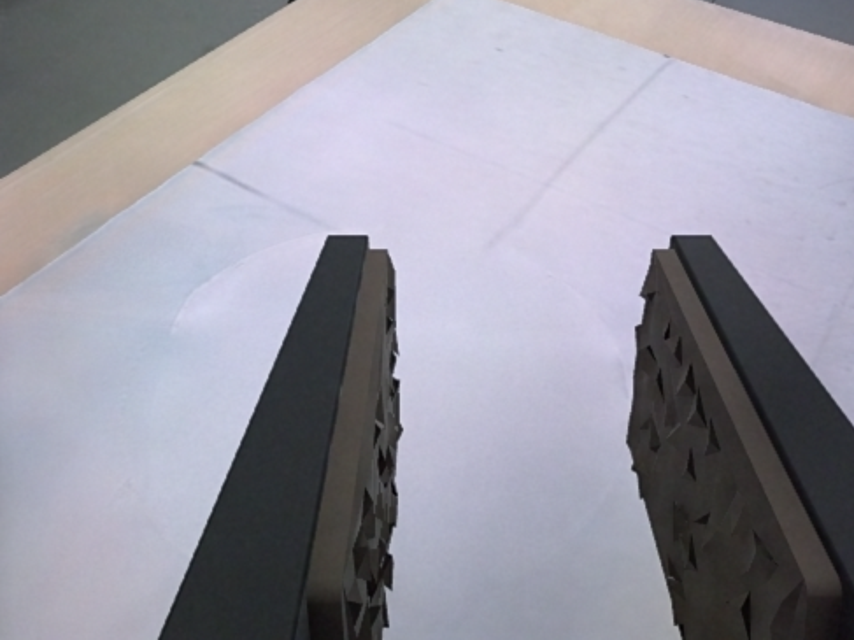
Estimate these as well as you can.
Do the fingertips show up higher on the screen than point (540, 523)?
yes
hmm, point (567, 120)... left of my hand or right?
right
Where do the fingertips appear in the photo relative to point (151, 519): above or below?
above
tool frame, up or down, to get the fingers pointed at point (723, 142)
down
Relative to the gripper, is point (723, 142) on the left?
no
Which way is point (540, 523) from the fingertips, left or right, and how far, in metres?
0.021 m to the right
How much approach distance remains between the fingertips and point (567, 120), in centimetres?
32.4 cm
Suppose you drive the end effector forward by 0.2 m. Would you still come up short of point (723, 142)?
yes
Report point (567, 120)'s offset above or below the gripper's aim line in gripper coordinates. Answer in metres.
0.078 m down
